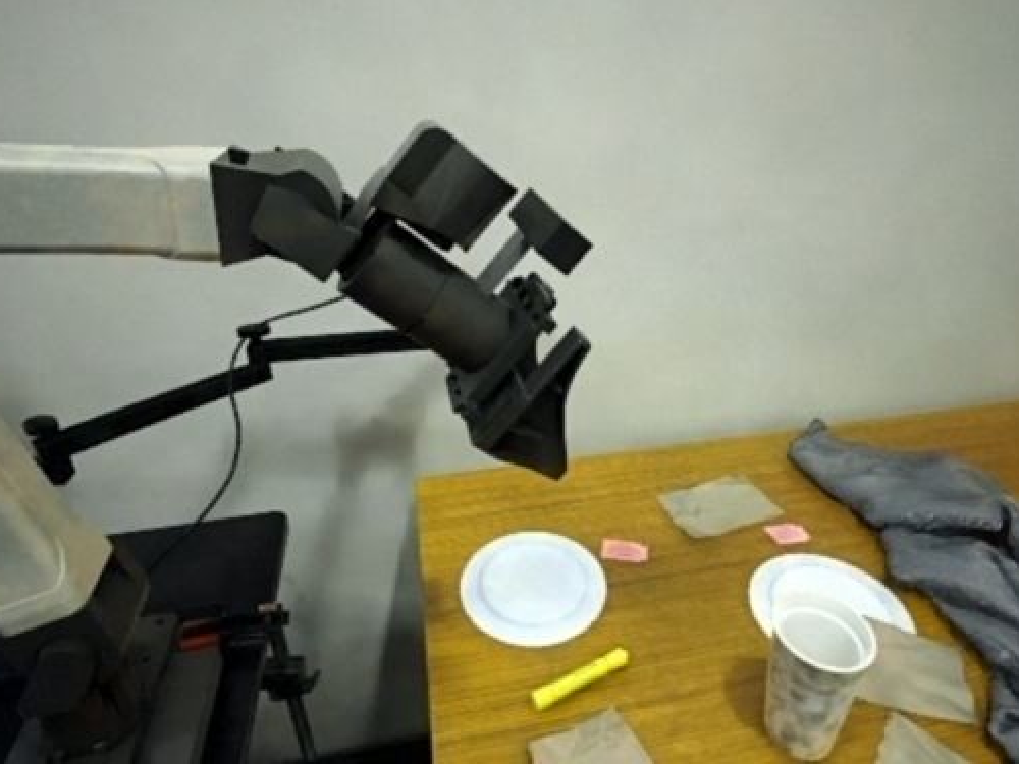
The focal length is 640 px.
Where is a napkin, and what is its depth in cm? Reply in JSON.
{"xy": [685, 510], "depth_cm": 95.5}
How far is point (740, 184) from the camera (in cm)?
97.0
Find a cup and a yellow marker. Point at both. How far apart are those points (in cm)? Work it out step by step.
Cup: pixel (801, 669), depth ≈ 57.5 cm
Yellow marker: pixel (545, 699), depth ≈ 67.3 cm
Difference in the image plane ≈ 24.3 cm
Depth difference = 67.3 - 57.5 = 9.8 cm
Distance = √(difference in the image plane² + depth difference²) = √(24.3² + 9.8²) = 26.2 cm
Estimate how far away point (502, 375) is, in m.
0.419
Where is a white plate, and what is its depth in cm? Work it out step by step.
Pixel: (514, 593)
Edge pixels: (460, 588), (606, 588)
Apparent size = 606 - 460 = 146 px
Actual size ≈ 18.7 cm
Distance from the camera = focal length · actual size / apparent size = 640 · 18.7 / 146 = 82.0 cm
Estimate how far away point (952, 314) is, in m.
1.150
